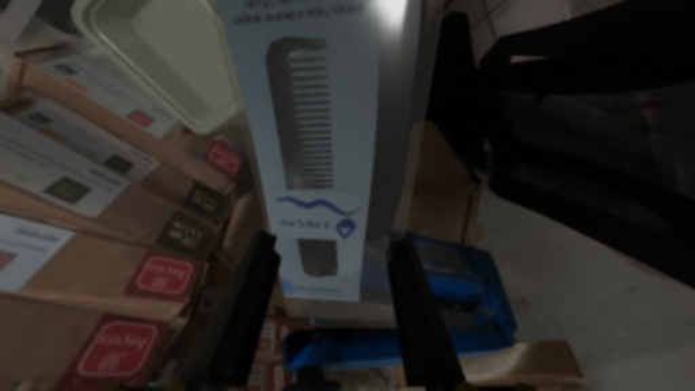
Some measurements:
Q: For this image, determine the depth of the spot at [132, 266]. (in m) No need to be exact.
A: 0.21 metres
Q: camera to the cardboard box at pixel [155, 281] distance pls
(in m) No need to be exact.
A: 0.21 metres
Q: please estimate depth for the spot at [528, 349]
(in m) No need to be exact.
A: 0.42 metres
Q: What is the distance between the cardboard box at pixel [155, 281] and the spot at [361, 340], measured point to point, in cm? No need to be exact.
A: 20 centimetres
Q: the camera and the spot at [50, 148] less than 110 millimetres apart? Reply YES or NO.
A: NO
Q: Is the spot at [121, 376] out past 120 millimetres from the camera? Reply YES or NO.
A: YES
